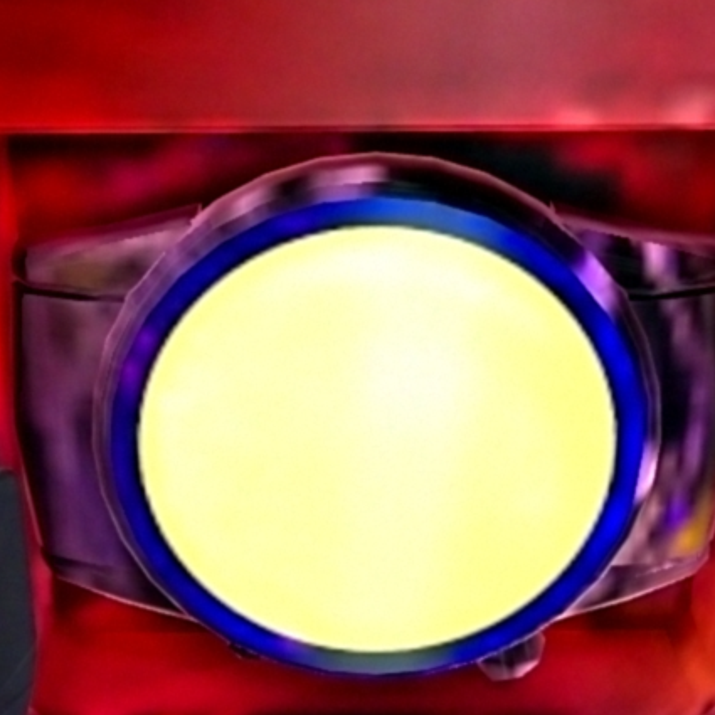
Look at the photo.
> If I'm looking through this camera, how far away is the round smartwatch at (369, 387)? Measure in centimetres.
About 9.0 centimetres.
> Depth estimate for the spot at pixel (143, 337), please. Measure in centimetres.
About 8.8 centimetres.
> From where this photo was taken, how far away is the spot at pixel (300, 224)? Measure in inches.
About 3.3 inches.
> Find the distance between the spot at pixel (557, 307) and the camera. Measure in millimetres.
About 87 millimetres.
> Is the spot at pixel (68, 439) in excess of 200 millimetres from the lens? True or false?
False.
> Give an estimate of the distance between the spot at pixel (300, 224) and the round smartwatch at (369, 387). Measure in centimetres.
About 1.3 centimetres.
